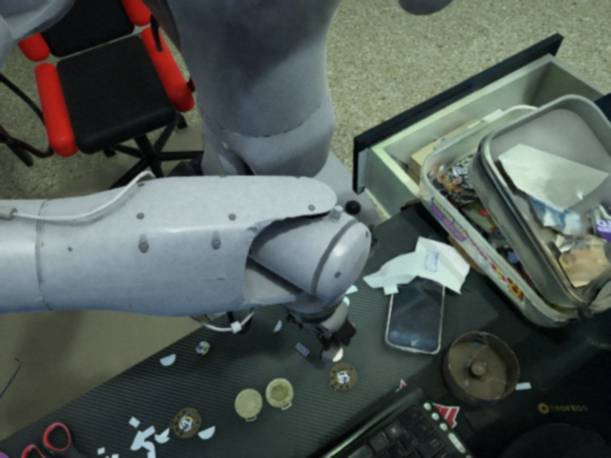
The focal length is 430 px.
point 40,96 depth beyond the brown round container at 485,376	879 millimetres
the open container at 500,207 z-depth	569 millimetres
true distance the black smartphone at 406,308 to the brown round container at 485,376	133 millimetres
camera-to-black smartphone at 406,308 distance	625 millimetres
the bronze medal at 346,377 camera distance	588 millimetres
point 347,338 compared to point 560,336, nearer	point 347,338
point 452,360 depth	588 millimetres
